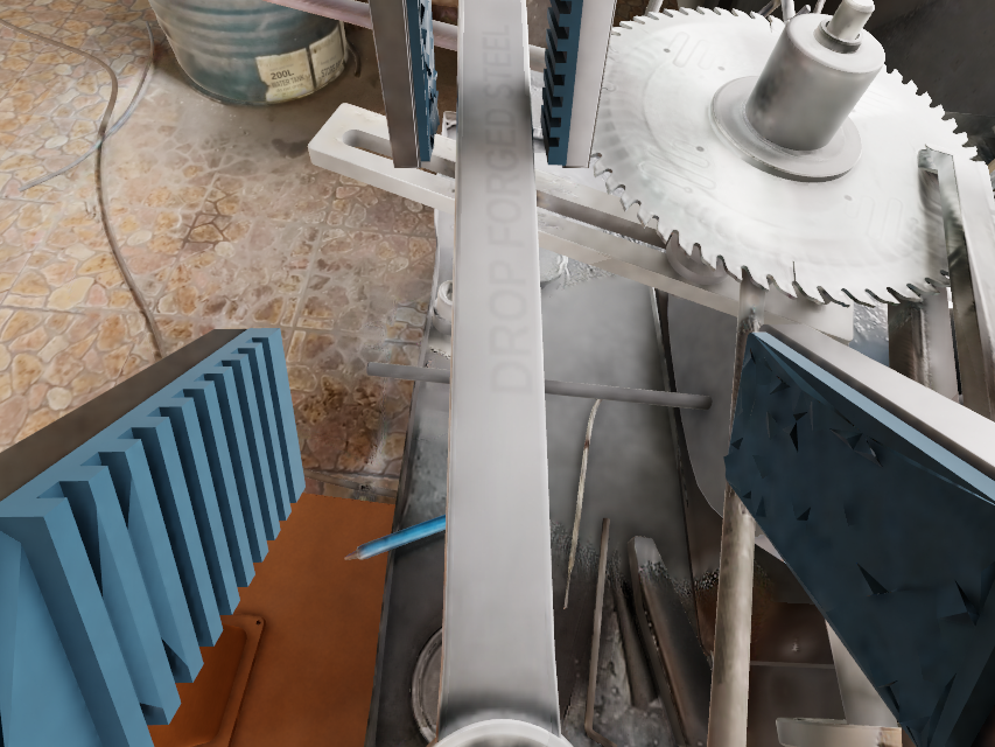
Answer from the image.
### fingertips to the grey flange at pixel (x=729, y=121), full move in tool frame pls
right 11.0 centimetres, then up 4.8 centimetres, then forward 21.9 centimetres

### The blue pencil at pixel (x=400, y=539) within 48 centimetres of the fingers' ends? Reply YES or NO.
YES

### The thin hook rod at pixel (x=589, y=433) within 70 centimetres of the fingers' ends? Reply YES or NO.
YES

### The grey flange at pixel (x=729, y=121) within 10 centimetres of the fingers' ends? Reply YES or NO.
NO

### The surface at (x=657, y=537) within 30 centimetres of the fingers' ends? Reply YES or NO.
NO

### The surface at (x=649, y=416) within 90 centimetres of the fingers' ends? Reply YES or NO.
YES

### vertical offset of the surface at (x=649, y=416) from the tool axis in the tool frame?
down 18.9 centimetres

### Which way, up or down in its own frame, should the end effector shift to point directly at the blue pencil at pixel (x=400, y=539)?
down

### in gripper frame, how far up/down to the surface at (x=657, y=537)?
down 25.8 centimetres

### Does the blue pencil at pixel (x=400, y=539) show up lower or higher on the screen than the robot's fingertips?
lower

